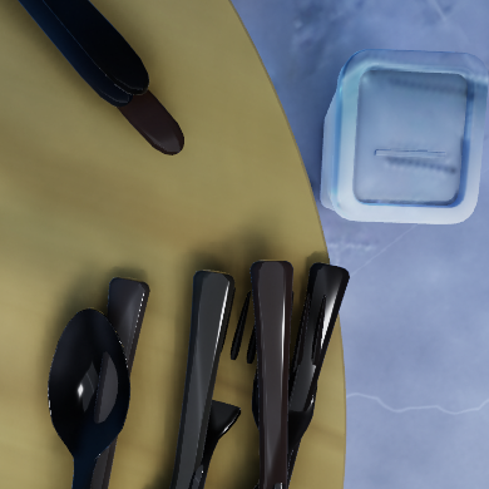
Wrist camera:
[request] What is the width of the pale container seen at (394, 156)? A rough figure will do.
[reply] 26 centimeters.
[request] Let me know the depth of the dark knife seen at (266, 304). A rough figure will do.
[reply] 12 centimeters.
